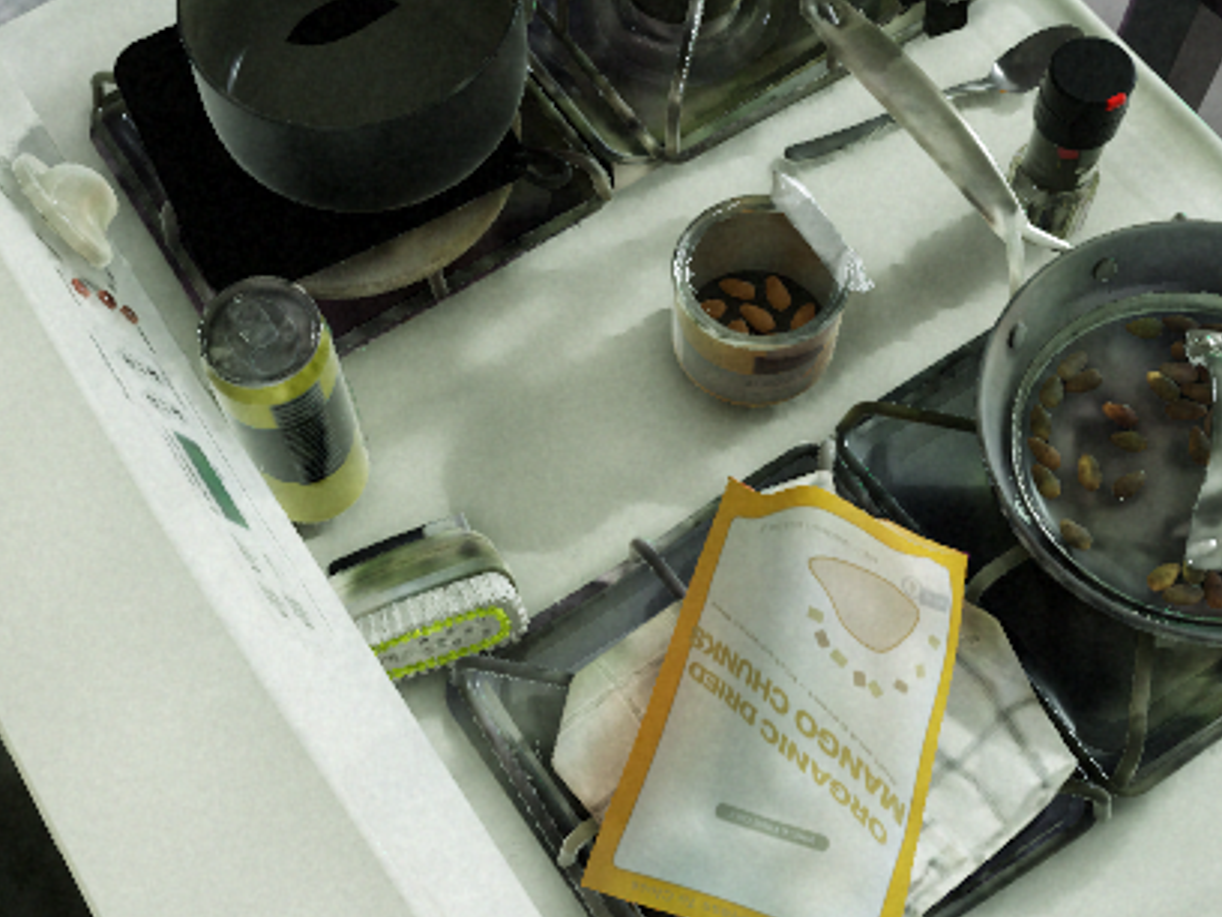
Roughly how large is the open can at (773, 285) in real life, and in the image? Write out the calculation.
Actual size ≈ 9.9 cm
Endpoints: (680, 359), (840, 234)
Size in pixels = √((840 − 680)² + (359 − 234)²) = 203 px
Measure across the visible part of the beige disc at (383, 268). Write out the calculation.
Actual size ≈ 9.7 cm
Endpoints: (320, 298), (497, 217)
Size in pixels = √((497 − 320)² + (298 − 217)²) = 195 px
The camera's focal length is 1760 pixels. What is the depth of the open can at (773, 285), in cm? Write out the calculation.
Depth = focal length × actual size / size in pixels = 1760 × 9.9 / 203 = 85.8 cm
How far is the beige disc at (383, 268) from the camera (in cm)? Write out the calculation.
Depth = focal length × actual size / size in pixels = 1760 × 9.7 / 195 = 87.5 cm
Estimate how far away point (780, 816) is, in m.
0.701
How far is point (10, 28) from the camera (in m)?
0.992
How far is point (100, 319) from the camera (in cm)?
66.4
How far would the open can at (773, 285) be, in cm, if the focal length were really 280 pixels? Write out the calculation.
Depth = focal length × actual size / size in pixels = 280 × 9.9 / 203 = 13.7 cm
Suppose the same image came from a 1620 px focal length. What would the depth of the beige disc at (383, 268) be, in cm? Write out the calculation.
Depth = focal length × actual size / size in pixels = 1620 × 9.7 / 195 = 80.6 cm
